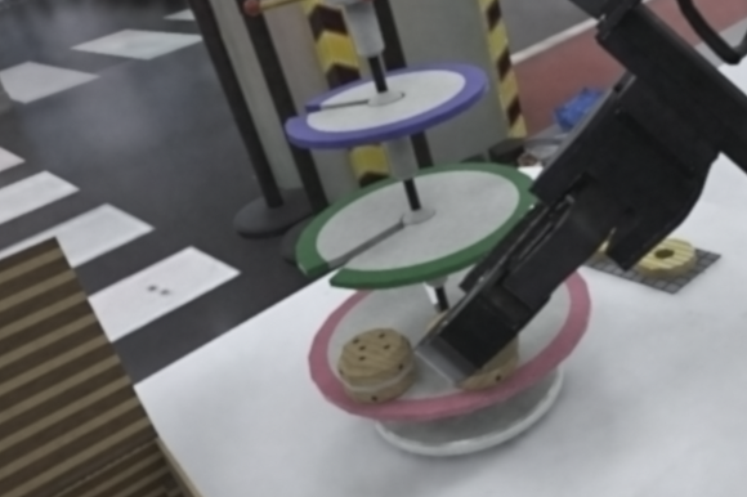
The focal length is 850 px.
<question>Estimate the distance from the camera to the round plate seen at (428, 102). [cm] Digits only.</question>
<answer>55.1</answer>
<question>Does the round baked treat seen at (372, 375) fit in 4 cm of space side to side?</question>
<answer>No</answer>
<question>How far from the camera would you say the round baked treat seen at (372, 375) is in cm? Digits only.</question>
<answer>56.3</answer>
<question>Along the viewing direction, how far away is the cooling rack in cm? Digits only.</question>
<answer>75.2</answer>
